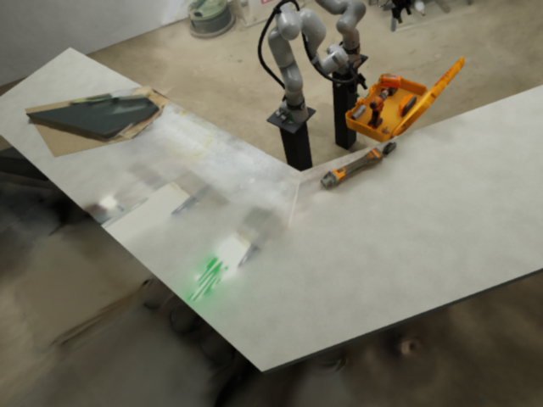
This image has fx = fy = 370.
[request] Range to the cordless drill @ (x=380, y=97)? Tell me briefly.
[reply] Roughly 2.27 metres from the viewpoint.
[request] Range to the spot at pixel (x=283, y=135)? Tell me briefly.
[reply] Roughly 2.63 metres from the viewpoint.
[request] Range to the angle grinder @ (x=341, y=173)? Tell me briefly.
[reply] Roughly 1.92 metres from the viewpoint.
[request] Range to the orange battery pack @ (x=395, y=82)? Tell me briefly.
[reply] Roughly 2.44 metres from the viewpoint.
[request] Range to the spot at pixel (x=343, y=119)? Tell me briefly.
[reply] Roughly 3.09 metres from the viewpoint.
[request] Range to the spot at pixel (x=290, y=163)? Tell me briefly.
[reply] Roughly 2.88 metres from the viewpoint.
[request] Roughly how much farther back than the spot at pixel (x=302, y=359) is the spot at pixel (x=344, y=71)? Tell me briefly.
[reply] The spot at pixel (x=344, y=71) sits 0.68 metres further back.
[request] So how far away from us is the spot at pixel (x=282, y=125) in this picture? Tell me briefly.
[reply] The depth is 2.47 metres.
